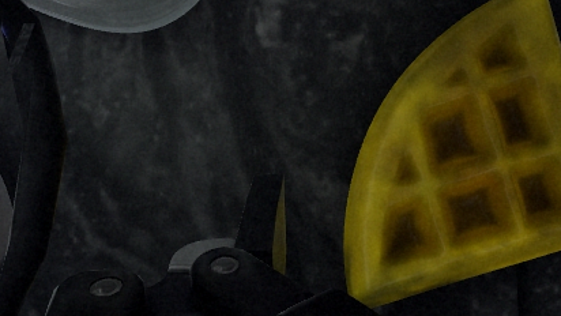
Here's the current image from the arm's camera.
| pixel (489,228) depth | 19.9cm |
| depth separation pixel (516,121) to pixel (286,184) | 3.2cm |
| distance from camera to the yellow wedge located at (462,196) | 20.3cm |
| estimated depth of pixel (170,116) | 24.1cm |
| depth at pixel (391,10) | 23.7cm |
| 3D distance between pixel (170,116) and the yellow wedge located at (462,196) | 10.4cm |
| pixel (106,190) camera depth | 24.1cm |
